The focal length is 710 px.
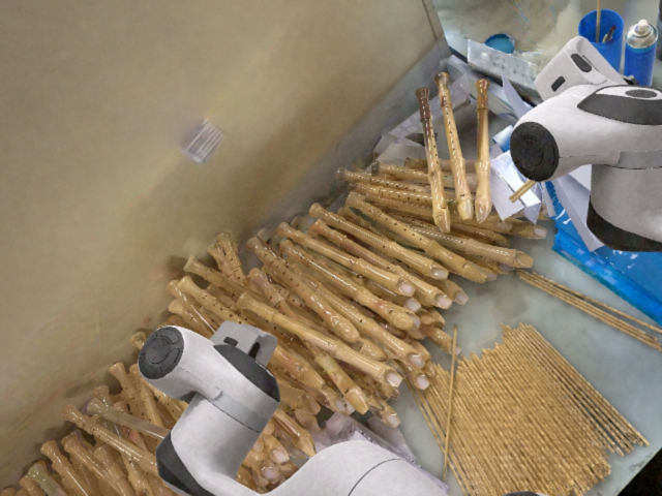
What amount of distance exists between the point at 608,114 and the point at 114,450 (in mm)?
1180

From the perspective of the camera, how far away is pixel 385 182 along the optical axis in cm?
145.9

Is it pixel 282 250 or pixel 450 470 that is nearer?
pixel 450 470

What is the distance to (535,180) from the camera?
2.652ft

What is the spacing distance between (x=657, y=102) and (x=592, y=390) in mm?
659

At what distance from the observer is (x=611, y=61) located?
4.197 ft

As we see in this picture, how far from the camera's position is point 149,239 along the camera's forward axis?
126.6 cm

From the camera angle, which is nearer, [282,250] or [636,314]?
[636,314]

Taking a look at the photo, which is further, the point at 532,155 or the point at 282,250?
the point at 282,250

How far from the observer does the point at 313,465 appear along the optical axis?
28.44 inches

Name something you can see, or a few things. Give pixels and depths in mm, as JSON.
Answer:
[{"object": "recorder", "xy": [299, 398], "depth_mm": 1151}, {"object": "blue spray can", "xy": [634, 61], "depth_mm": 1259}]

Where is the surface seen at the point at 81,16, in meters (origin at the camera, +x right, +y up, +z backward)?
(-0.331, 0.307, -0.939)

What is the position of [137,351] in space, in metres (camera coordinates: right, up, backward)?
(-0.392, -0.210, -1.434)

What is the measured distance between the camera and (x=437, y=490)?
0.671m

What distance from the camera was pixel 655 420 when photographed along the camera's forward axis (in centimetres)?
120.5

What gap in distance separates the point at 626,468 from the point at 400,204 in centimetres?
62.5

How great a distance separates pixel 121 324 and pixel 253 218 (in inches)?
12.87

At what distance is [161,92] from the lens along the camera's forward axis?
1.095 m
